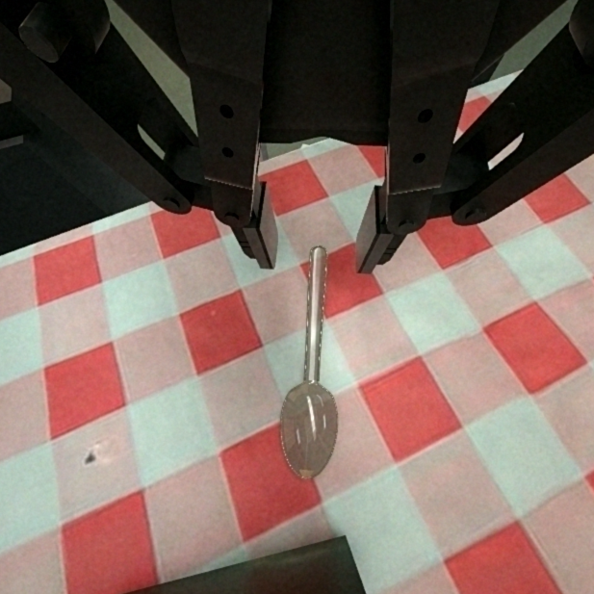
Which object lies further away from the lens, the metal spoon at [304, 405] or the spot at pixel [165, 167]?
metal spoon at [304, 405]

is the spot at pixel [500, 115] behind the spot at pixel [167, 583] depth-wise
no

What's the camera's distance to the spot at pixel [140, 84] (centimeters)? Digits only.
6.5

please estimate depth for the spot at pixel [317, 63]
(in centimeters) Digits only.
4.4

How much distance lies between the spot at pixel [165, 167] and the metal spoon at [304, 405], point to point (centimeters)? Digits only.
11.4

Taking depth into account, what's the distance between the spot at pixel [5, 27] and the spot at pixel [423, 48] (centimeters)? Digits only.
6.7

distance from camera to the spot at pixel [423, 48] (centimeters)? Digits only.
3.4

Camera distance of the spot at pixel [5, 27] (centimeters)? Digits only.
4.2

